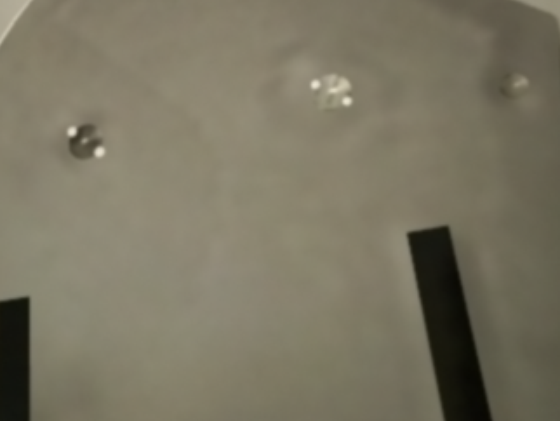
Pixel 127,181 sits one hundred ninety-four millimetres from the camera.
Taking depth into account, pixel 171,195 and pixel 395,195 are fifty-eight millimetres apart.
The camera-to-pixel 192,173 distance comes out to one hundred eighty-nine millimetres.
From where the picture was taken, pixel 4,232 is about one hundred ninety-nine millimetres away.
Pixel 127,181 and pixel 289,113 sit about forty-seven millimetres from each other.
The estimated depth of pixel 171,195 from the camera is one hundred eighty-nine millimetres.
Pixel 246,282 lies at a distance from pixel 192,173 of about thirty-three millimetres.
